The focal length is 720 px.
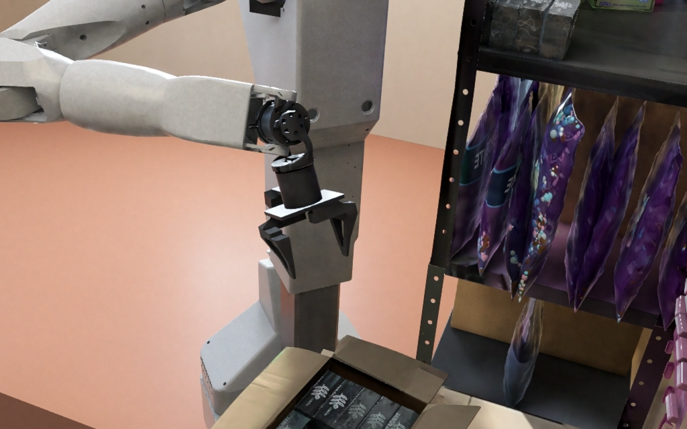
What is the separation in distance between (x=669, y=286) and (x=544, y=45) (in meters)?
0.414

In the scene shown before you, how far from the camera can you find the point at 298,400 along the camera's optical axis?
1.171 metres

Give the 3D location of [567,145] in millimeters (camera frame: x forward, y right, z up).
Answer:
(1043, 325, 101)

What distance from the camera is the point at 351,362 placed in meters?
1.229

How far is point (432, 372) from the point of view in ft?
4.027

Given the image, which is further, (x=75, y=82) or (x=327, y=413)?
(x=327, y=413)

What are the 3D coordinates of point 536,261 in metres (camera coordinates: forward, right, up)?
(1.129, 0.303, -0.073)

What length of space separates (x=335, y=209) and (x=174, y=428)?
5.281ft

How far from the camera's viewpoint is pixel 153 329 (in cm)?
276.1

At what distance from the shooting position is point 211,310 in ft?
9.408

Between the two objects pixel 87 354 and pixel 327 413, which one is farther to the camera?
pixel 87 354

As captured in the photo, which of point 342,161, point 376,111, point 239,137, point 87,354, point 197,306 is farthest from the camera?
point 197,306

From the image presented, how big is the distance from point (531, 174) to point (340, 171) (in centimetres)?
54.7

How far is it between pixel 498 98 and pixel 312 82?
35.6 centimetres

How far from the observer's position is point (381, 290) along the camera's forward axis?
3.013 m

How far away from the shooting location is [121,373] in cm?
256.5

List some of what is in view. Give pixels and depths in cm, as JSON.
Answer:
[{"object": "black soap bar", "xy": [327, 415], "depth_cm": 114.7}]

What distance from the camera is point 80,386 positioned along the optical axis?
8.226 feet
